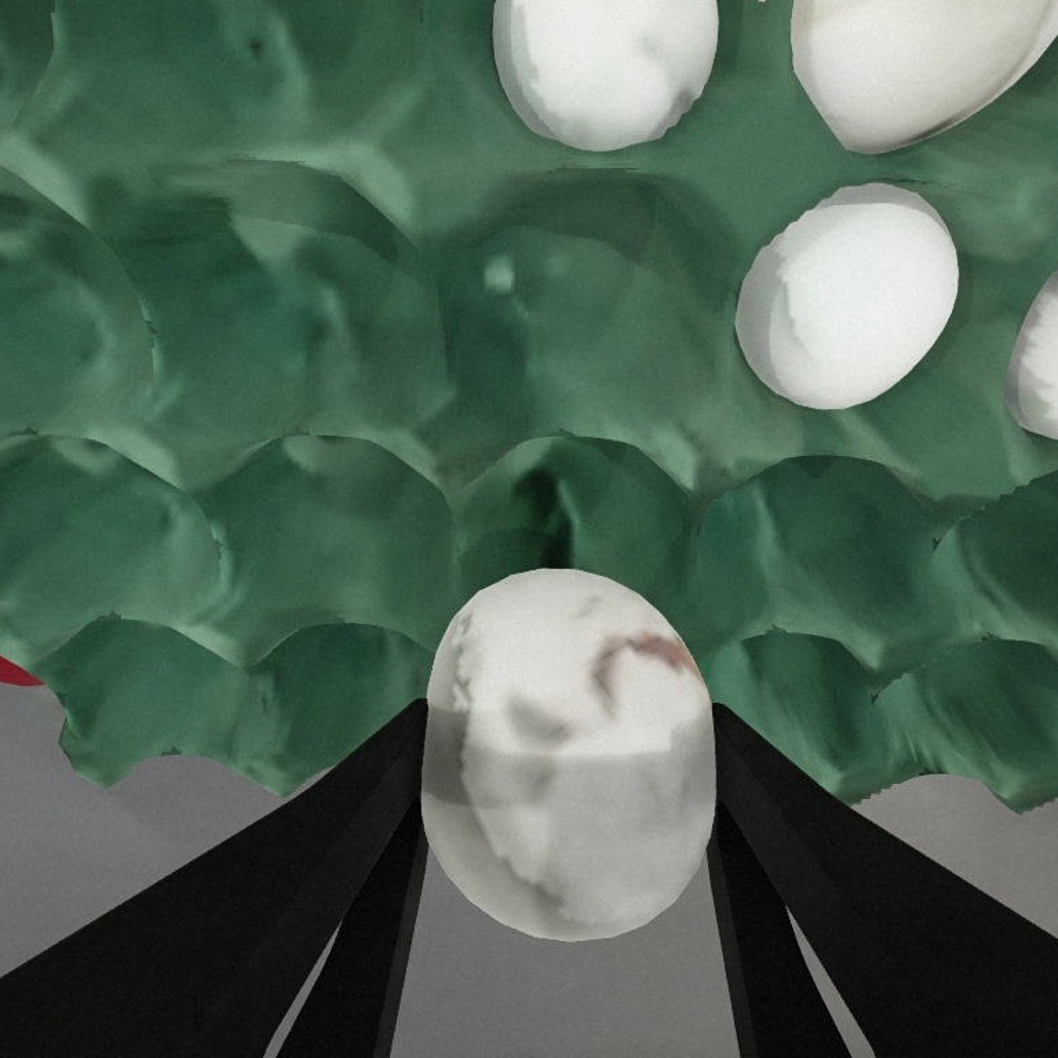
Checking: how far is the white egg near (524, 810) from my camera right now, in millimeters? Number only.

88

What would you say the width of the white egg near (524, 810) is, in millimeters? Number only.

41

